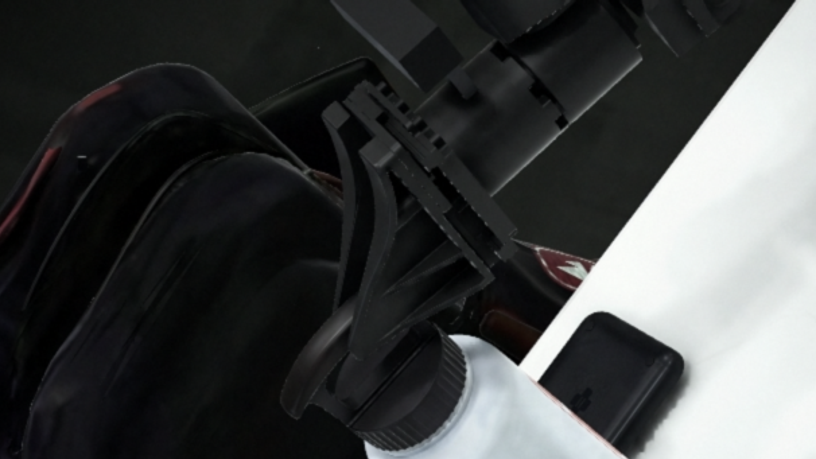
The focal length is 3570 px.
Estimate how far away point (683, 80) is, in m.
3.286
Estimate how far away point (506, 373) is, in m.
1.829
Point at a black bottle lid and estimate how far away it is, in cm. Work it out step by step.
Pixel: (430, 361)
Edge pixels: (305, 346), (455, 407)
Apparent size = √((455 − 305)² + (407 − 346)²) = 162 px
Real size ≈ 8.2 cm
Distance from the camera = focal length × real size / apparent size = 3570 × 8.2 / 162 = 180.7 cm
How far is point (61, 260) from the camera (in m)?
2.118
